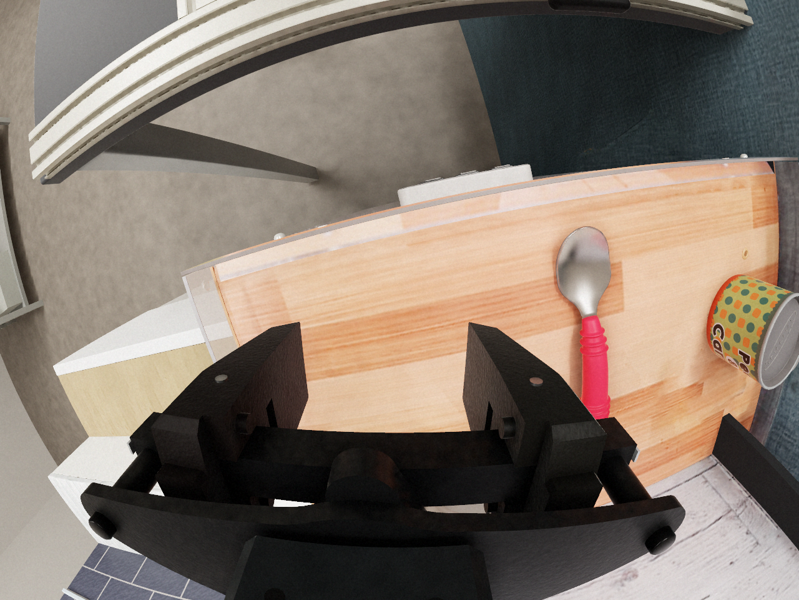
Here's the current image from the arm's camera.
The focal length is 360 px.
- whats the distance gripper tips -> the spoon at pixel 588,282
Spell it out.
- fourteen centimetres
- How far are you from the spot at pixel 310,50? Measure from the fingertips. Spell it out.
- nineteen centimetres
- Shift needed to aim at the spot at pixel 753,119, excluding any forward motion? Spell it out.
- right: thirty centimetres, up: fourteen centimetres
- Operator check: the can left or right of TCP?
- right
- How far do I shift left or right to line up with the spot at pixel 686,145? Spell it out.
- right: thirty centimetres
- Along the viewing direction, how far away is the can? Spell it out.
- fourteen centimetres
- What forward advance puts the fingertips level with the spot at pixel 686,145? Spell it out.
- twenty-one centimetres
